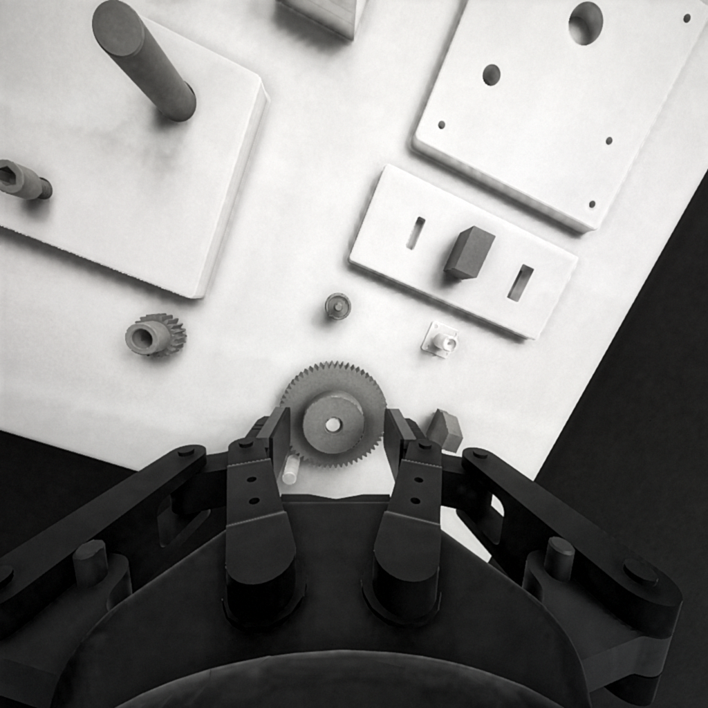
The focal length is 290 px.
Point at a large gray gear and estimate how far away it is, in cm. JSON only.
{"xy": [308, 415], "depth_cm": 15.4}
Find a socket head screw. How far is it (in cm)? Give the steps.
Location: (24, 188)
Edges: (19, 197), (28, 168)
Apparent size = sqrt((28 - 19)^2 + (197 - 168)^2) = 30 px
Real size: about 1.3 cm
Depth = focal length * real size / apparent size = 290 * 1.3 / 30 = 12.6 cm
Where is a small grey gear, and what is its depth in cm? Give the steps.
Location: (148, 333)
Edges: (153, 313), (158, 356)
Apparent size = sqrt((158 - 153)^2 + (356 - 313)^2) = 43 px
Real size: about 2.2 cm
Depth = focal length * real size / apparent size = 290 * 2.2 / 43 = 14.8 cm
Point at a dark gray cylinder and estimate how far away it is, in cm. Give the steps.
Location: (119, 25)
Edges: (125, 74), (162, 49)
Apparent size = sqrt((162 - 125)^2 + (74 - 49)^2) = 45 px
Real size: about 1.6 cm
Depth = focal length * real size / apparent size = 290 * 1.6 / 45 = 10.3 cm
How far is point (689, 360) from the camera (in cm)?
19.3
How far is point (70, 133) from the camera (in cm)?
12.9
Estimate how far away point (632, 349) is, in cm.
18.9
